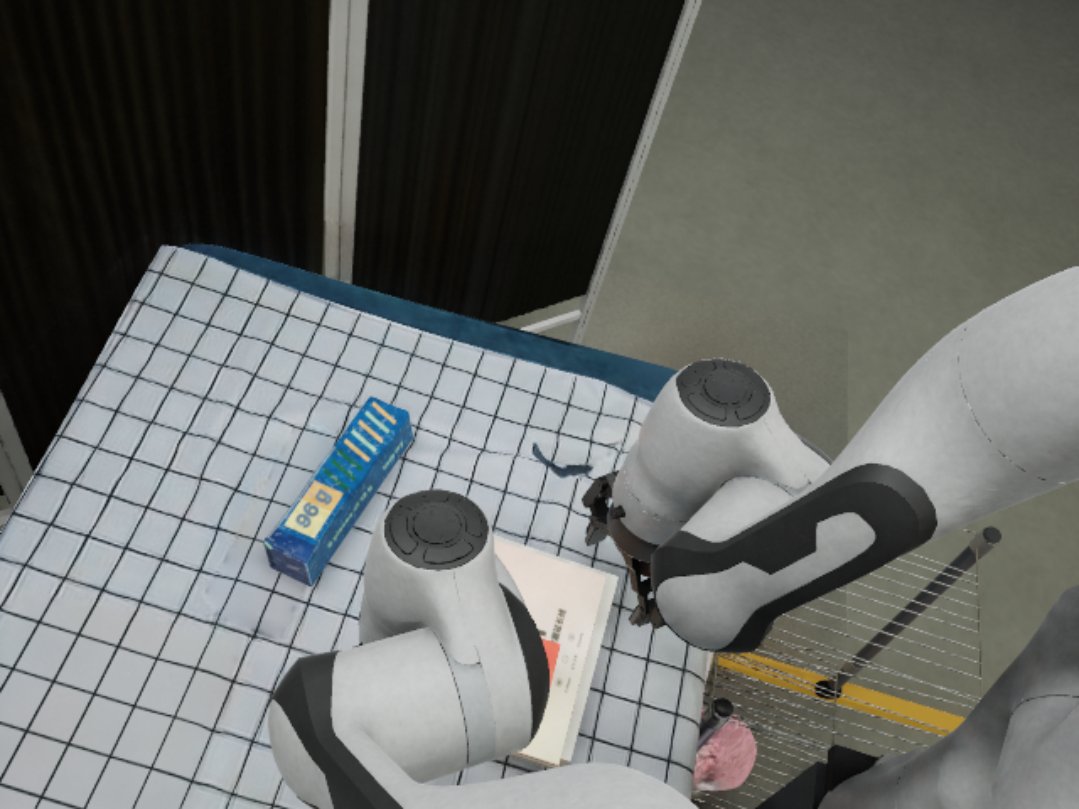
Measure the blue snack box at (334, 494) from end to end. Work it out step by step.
True span ≈ 21.3 cm
Edge pixels: (281, 572), (395, 406)
Span in pixels = √((395 - 281)² + (572 - 406)²) = 201 px
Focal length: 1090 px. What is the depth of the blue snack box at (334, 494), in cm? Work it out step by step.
Depth = focal length × true span / span in pixels = 1090 × 21.3 / 201 = 115.5 cm
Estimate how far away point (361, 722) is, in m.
0.655
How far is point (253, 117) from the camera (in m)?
1.320
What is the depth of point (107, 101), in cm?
119.5
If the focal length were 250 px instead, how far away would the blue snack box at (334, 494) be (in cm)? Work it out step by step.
Depth = focal length × true span / span in pixels = 250 × 21.3 / 201 = 26.5 cm
